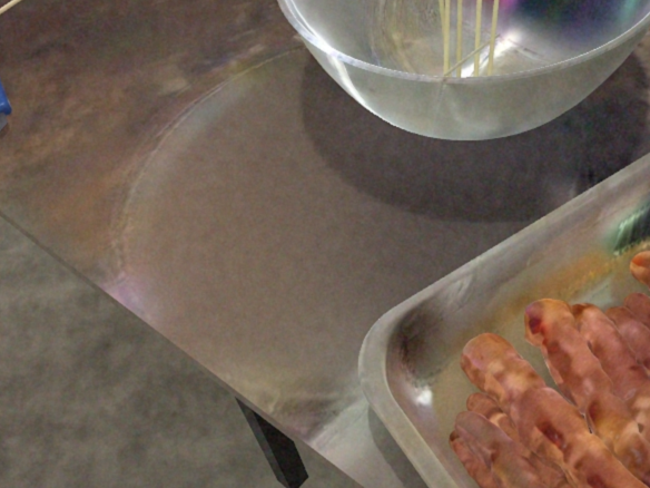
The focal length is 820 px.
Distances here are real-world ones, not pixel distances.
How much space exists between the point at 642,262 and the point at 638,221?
3.2 centimetres

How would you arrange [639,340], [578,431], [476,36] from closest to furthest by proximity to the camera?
[578,431]
[639,340]
[476,36]

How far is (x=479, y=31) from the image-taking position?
1.779ft

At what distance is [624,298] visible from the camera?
45.0 cm

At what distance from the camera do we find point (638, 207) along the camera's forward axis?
464mm

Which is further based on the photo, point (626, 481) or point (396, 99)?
point (396, 99)

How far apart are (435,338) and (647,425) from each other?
11.3 centimetres

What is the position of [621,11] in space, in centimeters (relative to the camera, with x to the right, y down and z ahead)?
(19.3, -15.1, 53.0)

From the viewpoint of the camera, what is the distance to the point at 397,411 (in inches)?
15.31

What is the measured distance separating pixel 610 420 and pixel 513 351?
0.062 meters

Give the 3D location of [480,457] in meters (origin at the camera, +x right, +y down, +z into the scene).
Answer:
(0.074, 0.102, 0.388)

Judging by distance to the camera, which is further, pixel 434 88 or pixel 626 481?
pixel 434 88

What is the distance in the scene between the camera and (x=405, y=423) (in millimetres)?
385

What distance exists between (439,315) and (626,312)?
0.100m

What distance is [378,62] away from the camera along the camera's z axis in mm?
586

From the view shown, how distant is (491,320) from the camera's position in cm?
44.7

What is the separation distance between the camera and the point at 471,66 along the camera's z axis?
580 millimetres
